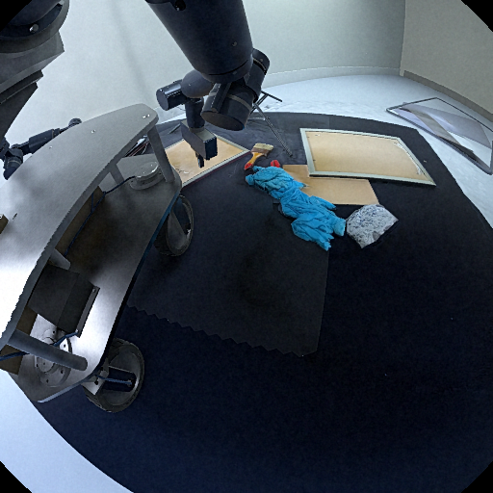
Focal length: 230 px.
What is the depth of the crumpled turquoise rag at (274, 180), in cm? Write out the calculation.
True span ≈ 16.5 cm
Edges: (245, 180), (293, 180)
Span in the image = 293 - 245 = 48 px
Distance = focal length × true span / span in the image = 230 × 16.5 / 48 = 79.1 cm
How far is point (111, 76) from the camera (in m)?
0.912
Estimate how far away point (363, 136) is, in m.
0.928
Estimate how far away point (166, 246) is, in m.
0.521
